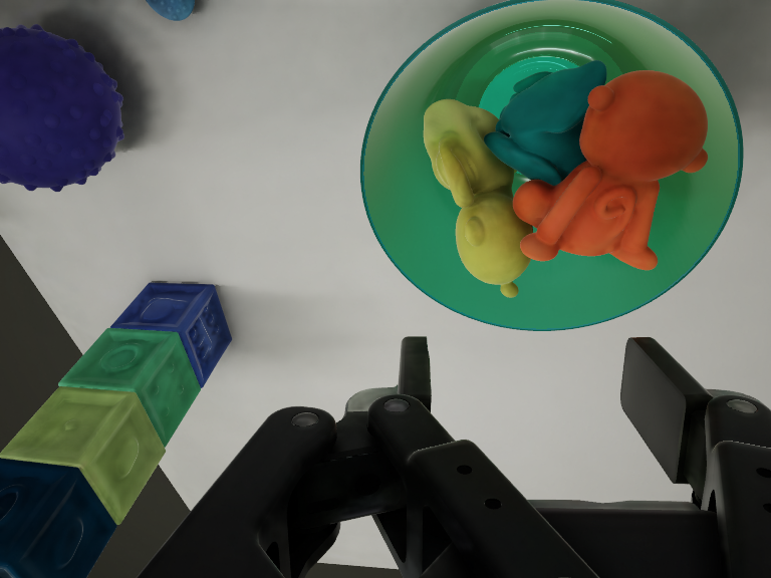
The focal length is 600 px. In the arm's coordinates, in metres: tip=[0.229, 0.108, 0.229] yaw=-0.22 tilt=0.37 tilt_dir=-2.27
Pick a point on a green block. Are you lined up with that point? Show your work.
Green block: pixel (118, 352)
Spot straight below the gripper: (530, 161)
Error right in the picture ≈ -0.240 m
Error up in the picture ≈ -0.140 m
Picture right, in the arm's axes = (cos(yaw), sin(yaw)) = (cos(-0.22), sin(-0.22)) = (0.976, -0.218)
Picture up, in the arm's axes = (-sin(yaw), cos(yaw)) = (0.218, 0.976)
Move = error right · picture right + error up · picture up = -0.240 · (0.976, -0.218) + (-0.140) · (0.218, 0.976) = (-0.265, -0.084) m
New position = tip + move = (0.229, 0.108) + (-0.265, -0.084) = (-0.036, 0.024) m
Distance to move = √((-0.265)² + (-0.084)²) = 0.278 m
Lined up (within 0.02 m)? 0.278 ≥ 0.02, so no
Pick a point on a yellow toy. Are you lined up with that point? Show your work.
Yellow toy: pixel (460, 137)
Spot straight below the gripper: (530, 161)
Error right in the picture ≈ -0.032 m
Error up in the picture ≈ 0.007 m
Picture right, in the arm's axes = (cos(yaw), sin(yaw)) = (cos(-0.22), sin(-0.22)) = (0.976, -0.218)
Picture up, in the arm's axes = (-sin(yaw), cos(yaw)) = (0.218, 0.976)
Move = error right · picture right + error up · picture up = -0.032 · (0.976, -0.218) + 0.007 · (0.218, 0.976) = (-0.030, 0.014) m
New position = tip + move = (0.229, 0.108) + (-0.030, 0.014) = (0.199, 0.122) m
Distance to move = √((-0.030)² + 0.014²) = 0.033 m
Lined up (within 0.02 m)? 0.033 ≥ 0.02, so no
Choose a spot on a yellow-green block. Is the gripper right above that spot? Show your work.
Yellow-green block: pixel (112, 448)
Spot straight below the gripper: (530, 161)
Error right in the picture ≈ -0.209 m
Error up in the picture ≈ -0.149 m
Picture right, in the arm's axes = (cos(yaw), sin(yaw)) = (cos(-0.22), sin(-0.22)) = (0.976, -0.218)
Picture up, in the arm's axes = (-sin(yaw), cos(yaw)) = (0.218, 0.976)
Move = error right · picture right + error up · picture up = -0.209 · (0.976, -0.218) + (-0.149) · (0.218, 0.976) = (-0.236, -0.100) m
New position = tip + move = (0.229, 0.108) + (-0.236, -0.100) = (-0.007, 0.008) m
Distance to move = √((-0.236)² + (-0.100)²) = 0.256 m
Lined up (within 0.02 m)? 0.256 ≥ 0.02, so no
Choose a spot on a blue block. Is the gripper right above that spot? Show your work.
Blue block: pixel (200, 339)
Spot straight below the gripper: (530, 161)
Error right in the picture ≈ -0.206 m
Error up in the picture ≈ -0.156 m
Picture right, in the arm's axes = (cos(yaw), sin(yaw)) = (cos(-0.22), sin(-0.22)) = (0.976, -0.218)
Picture up, in the arm's axes = (-sin(yaw), cos(yaw)) = (0.218, 0.976)
Move = error right · picture right + error up · picture up = -0.206 · (0.976, -0.218) + (-0.156) · (0.218, 0.976) = (-0.235, -0.107) m
New position = tip + move = (0.229, 0.108) + (-0.235, -0.107) = (-0.006, 0.001) m
Distance to move = √((-0.235)² + (-0.107)²) = 0.258 m
Lined up (within 0.02 m)? 0.258 ≥ 0.02, so no
